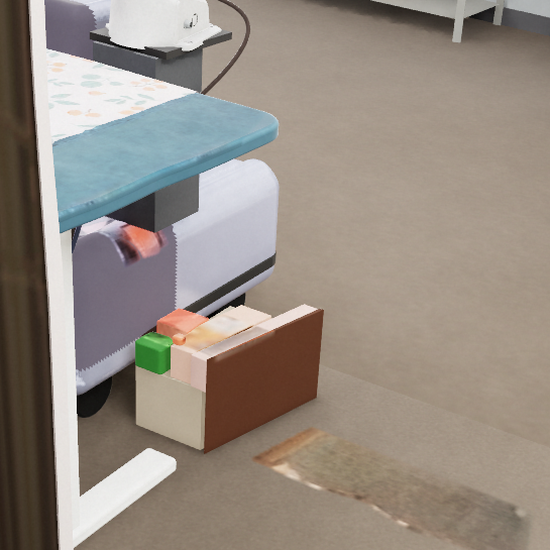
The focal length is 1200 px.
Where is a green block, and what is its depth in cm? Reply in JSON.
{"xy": [149, 357], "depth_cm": 230.5}
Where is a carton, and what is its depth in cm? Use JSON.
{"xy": [211, 408], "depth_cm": 230.3}
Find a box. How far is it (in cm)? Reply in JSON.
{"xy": [208, 332], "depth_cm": 233.7}
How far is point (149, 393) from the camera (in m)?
2.351
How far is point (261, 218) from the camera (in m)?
2.661
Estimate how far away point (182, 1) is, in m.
2.131
